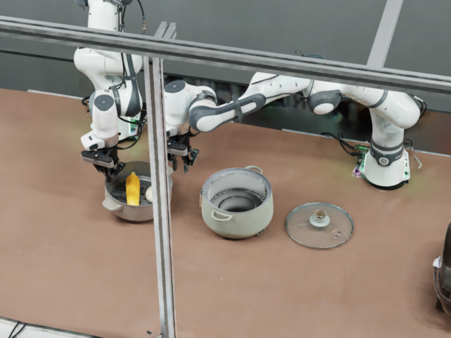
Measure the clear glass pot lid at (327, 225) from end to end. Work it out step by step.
Actual span ≈ 23.7 cm
Endpoints: (285, 225), (353, 225)
Apparent span = 353 - 285 = 68 px
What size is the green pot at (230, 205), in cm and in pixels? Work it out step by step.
Actual span ≈ 25.0 cm
Endpoints: (201, 207), (272, 198)
Apparent span = sqrt((272 - 201)^2 + (207 - 198)^2) = 72 px
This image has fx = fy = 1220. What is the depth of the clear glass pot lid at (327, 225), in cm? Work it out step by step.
Depth = focal length * actual span / apparent span = 1220 * 23.7 / 68 = 425.2 cm
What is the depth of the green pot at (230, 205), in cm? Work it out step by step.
Depth = focal length * actual span / apparent span = 1220 * 25.0 / 72 = 423.6 cm
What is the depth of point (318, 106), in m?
4.039
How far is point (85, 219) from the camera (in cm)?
438.6
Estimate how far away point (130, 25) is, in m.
5.330
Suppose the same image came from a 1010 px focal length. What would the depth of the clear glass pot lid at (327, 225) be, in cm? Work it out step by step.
Depth = focal length * actual span / apparent span = 1010 * 23.7 / 68 = 352.0 cm
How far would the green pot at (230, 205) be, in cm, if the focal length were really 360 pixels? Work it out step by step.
Depth = focal length * actual span / apparent span = 360 * 25.0 / 72 = 125.0 cm
